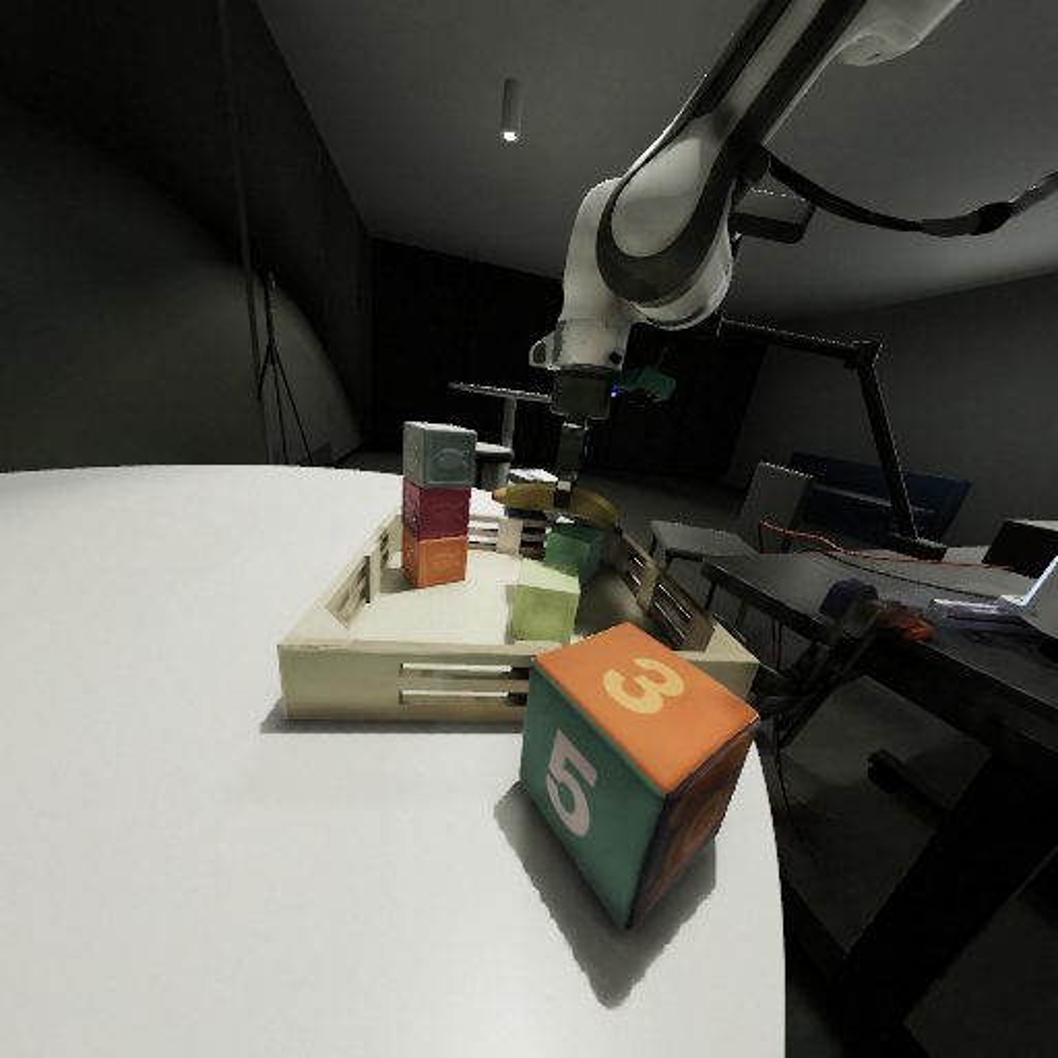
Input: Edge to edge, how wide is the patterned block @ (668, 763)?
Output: It's about 4.2 inches across.
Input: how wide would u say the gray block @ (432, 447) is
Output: The gray block @ (432, 447): about 2.8 inches.
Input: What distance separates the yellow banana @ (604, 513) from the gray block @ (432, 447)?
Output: Estimated: 9.5 inches.
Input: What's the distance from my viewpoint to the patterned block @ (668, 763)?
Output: I'd say 5.1 inches.
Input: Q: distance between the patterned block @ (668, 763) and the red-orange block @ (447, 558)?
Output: Straight line: 11.2 inches.
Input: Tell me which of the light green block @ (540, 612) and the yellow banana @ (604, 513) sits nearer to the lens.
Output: The light green block is nearer.
